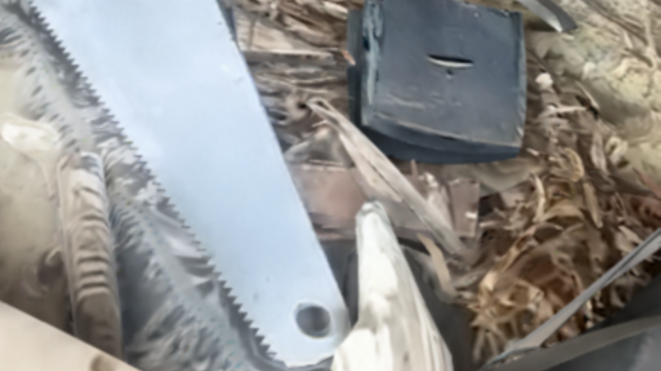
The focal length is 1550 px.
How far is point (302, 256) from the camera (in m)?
0.524
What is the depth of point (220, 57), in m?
0.582
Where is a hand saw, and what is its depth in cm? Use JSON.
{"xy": [126, 14], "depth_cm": 59.7}
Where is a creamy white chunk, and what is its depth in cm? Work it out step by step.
Position in the image: (409, 348)
Endpoints: (339, 345), (425, 306)
Size in the image = sqrt((425 - 339)^2 + (345 - 306)^2) = 94 px
Physical size: about 3.1 cm
Distance = focal length * physical size / size in the image = 1550 * 3.1 / 94 = 51.1 cm
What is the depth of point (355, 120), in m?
0.563
